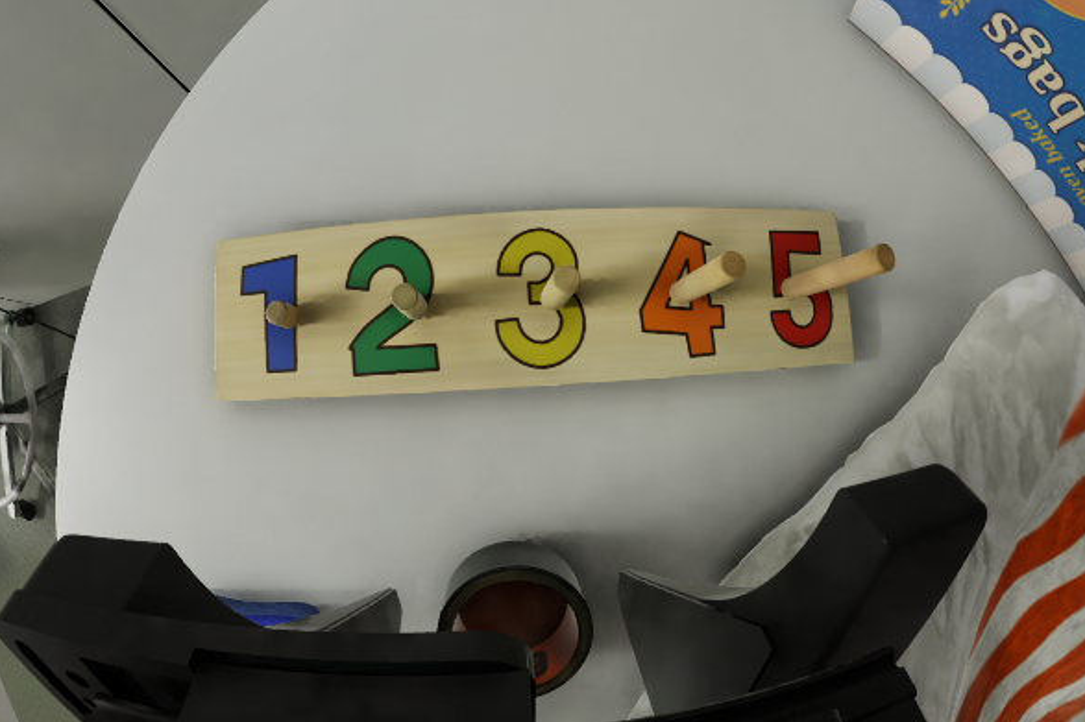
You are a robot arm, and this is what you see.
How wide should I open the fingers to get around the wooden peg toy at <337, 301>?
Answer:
Roughly 5.3 cm
